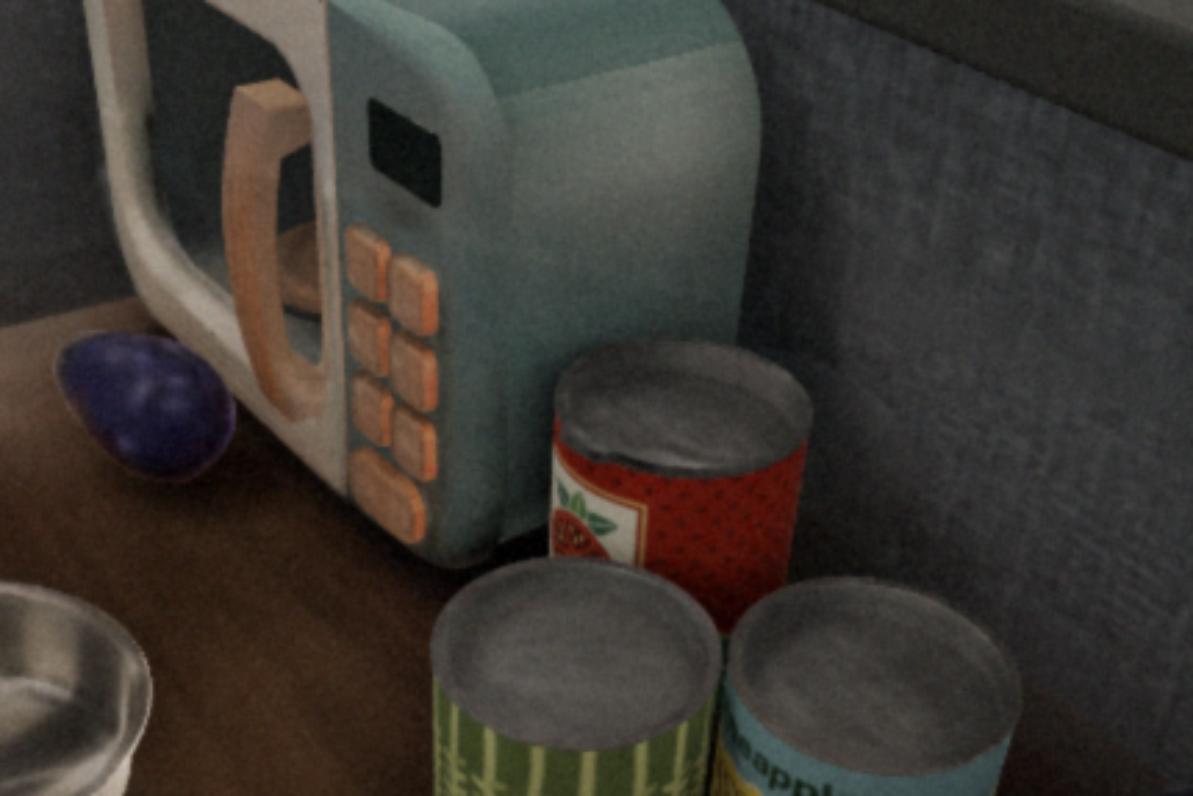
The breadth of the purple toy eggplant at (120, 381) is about 4cm.
